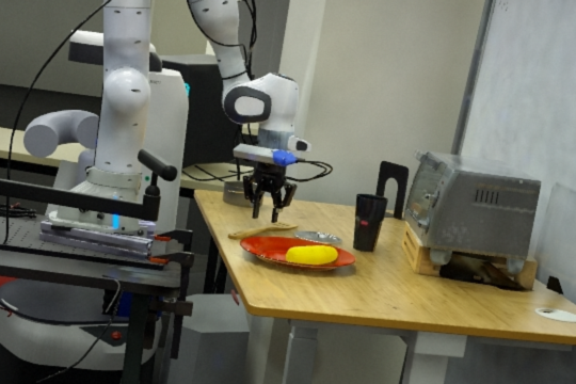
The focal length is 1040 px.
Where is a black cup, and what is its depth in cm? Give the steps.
Pixel: (367, 240)
Opposite edges: (367, 251), (372, 195)
Size in the image = √((372 − 367)² + (251 − 195)²) = 56 px
True size ≈ 14.3 cm
Distance = focal length × true size ÷ size in the image = 1040 × 14.3 ÷ 56 = 265.6 cm
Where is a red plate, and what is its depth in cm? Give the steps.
Pixel: (269, 251)
Opposite edges: (240, 245), (355, 262)
Size in the image = √((355 − 240)² + (262 − 245)²) = 116 px
True size ≈ 25.3 cm
Distance = focal length × true size ÷ size in the image = 1040 × 25.3 ÷ 116 = 226.8 cm
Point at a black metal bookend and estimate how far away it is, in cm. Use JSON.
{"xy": [393, 170], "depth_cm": 302.1}
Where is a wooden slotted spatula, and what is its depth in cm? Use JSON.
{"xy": [277, 227], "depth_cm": 260.6}
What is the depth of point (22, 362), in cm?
327.3
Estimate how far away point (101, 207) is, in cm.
202.6
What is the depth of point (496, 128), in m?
2.918
